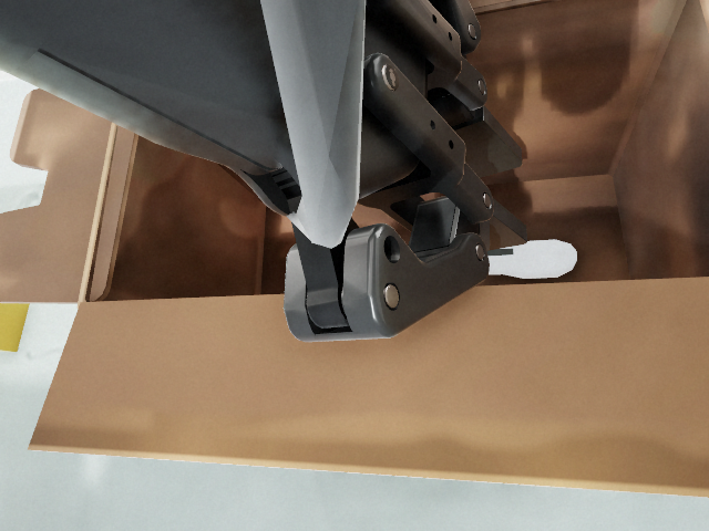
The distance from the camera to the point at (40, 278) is 18.5 cm.
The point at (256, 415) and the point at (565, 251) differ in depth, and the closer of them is the point at (256, 415).
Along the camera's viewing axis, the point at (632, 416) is 11.2 cm out.
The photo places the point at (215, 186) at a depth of 27.0 cm.
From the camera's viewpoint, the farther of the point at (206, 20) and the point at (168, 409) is the point at (168, 409).
